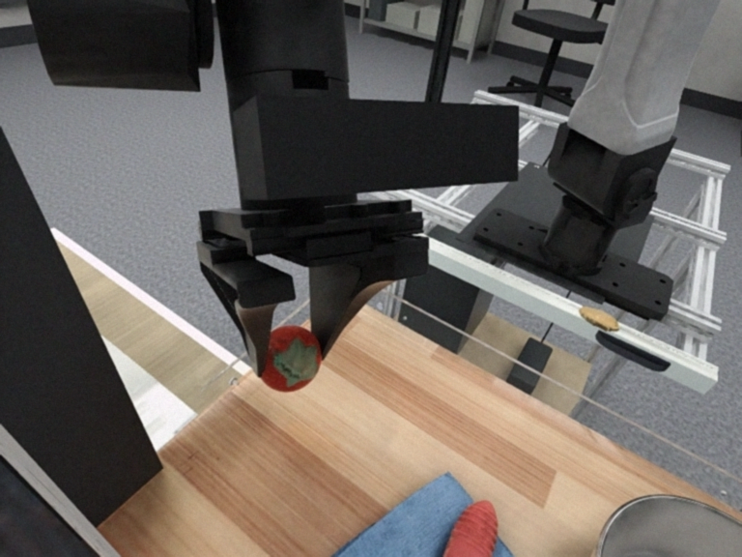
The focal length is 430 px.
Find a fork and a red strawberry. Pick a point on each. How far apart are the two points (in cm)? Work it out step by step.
Fork: pixel (470, 542), depth: about 24.0 cm
Red strawberry: pixel (282, 374), depth: about 25.6 cm
Offset in the image plane: about 14.0 cm
Depth offset = 25.6 - 24.0 = 1.6 cm
Straight-line distance = sqrt(offset in the image plane^2 + depth offset^2) = sqrt(14.0^2 + 1.6^2) = 14.1 cm
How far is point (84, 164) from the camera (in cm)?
167.0
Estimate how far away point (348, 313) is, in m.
0.242
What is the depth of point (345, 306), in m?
0.236
